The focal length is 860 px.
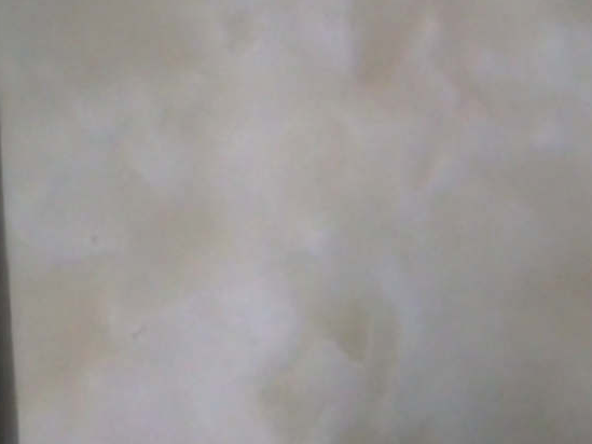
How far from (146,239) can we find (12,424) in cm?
4.2

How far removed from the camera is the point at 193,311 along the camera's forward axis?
164 millimetres

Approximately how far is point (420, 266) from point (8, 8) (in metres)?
0.104

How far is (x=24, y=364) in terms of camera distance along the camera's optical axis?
0.164m

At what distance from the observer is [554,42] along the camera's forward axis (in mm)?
176

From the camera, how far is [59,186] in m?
0.174

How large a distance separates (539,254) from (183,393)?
7.3cm

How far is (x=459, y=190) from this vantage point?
6.61 inches

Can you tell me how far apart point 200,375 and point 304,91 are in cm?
6.1

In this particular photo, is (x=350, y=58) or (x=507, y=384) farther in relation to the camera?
(x=350, y=58)

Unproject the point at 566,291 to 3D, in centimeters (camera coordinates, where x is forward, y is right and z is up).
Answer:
(16.0, 5.2, -1.3)

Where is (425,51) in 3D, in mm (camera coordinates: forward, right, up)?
(178, 27, 35)

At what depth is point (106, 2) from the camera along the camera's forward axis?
7.36 inches

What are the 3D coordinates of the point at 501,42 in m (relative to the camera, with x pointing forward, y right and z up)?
(0.177, 0.043, 0.037)

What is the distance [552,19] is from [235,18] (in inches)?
2.62

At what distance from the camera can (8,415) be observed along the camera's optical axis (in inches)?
6.33

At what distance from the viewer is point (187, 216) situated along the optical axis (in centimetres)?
17.1

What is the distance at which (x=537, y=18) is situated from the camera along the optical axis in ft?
0.586

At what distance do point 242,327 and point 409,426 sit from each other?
3.6 cm
